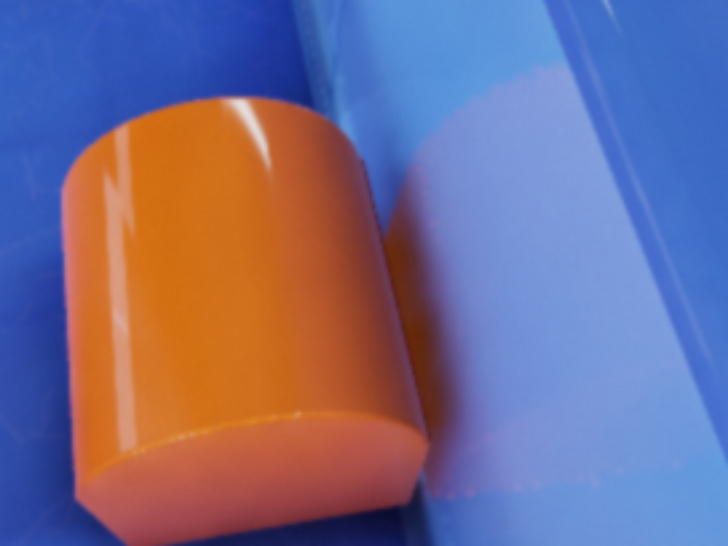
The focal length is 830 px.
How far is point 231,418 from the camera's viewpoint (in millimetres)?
61

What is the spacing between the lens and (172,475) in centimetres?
6.8

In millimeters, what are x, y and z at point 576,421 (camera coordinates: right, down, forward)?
(12, 9, 50)

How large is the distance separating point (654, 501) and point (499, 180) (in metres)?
0.025

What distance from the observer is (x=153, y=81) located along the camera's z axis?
122 mm

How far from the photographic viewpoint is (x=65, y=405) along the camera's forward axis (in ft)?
0.318

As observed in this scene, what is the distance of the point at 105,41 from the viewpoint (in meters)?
0.126

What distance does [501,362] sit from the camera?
0.202ft

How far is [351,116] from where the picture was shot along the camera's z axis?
10.7cm

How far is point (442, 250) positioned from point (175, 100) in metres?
0.062

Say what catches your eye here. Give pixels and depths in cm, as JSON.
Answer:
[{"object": "orange half round block", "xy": [169, 279], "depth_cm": 6.7}]

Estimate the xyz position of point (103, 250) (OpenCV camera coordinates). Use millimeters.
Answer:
(-23, -2, 72)

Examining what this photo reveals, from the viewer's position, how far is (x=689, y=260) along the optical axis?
3.9 centimetres
